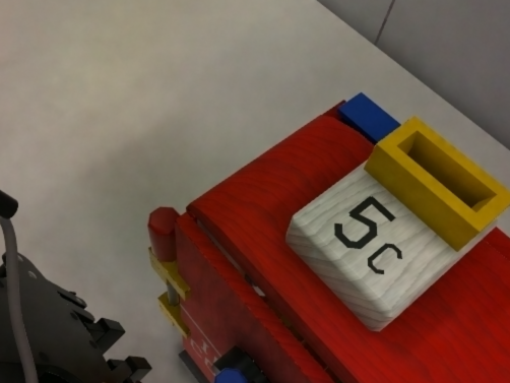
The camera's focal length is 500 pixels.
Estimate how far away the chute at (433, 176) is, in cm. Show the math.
Physical span ≈ 3.8 cm
Opposite edges: (387, 135), (487, 225)
Span in the image = √((487 − 387)² + (225 − 135)²) = 135 px
Distance from the camera = focal length × physical span / span in the image = 500 × 3.8 / 135 = 14.1 cm
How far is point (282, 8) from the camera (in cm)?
57.5
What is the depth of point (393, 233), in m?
0.152
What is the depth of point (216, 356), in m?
0.273
